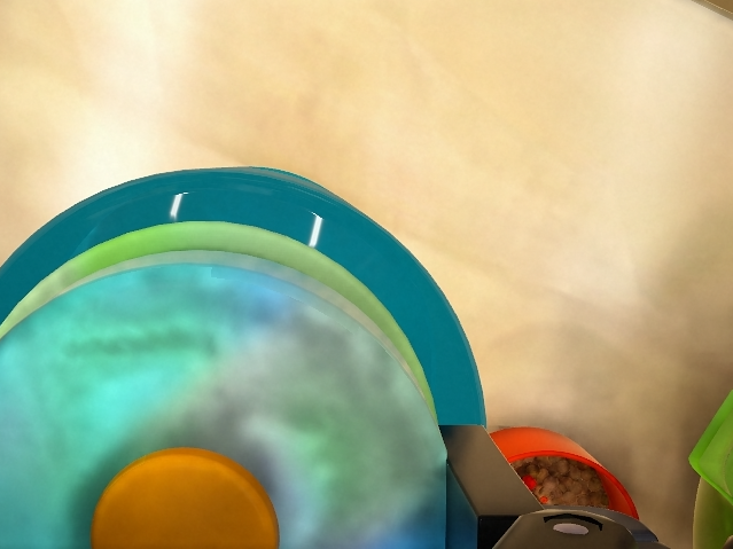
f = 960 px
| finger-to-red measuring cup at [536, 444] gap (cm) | 24.6 |
